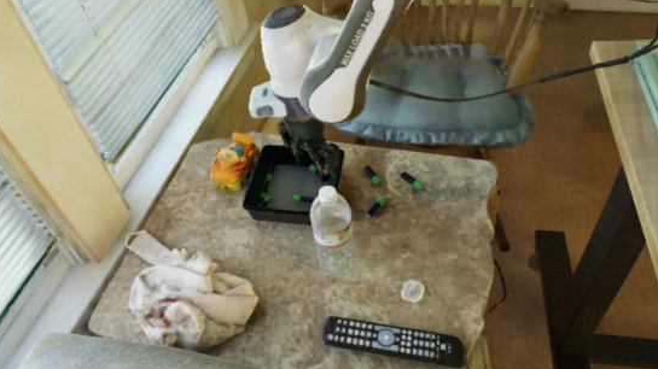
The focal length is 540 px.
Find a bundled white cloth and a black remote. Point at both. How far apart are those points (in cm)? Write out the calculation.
Bundled white cloth: pixel (167, 305), depth ≈ 84.9 cm
Black remote: pixel (388, 337), depth ≈ 81.8 cm
Difference across the image ≈ 34.6 cm
Depth difference = 84.9 − 81.8 = 3.1 cm
Total distance = √(difference across the image² + depth difference²) = √(34.6² + 3.1²) = 34.7 cm
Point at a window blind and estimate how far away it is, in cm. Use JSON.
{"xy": [150, 50], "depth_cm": 115.6}
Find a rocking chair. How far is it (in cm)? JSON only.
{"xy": [548, 4], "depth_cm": 117.2}
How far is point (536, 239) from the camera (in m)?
1.444
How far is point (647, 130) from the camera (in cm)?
85.2
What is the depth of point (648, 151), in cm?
82.4
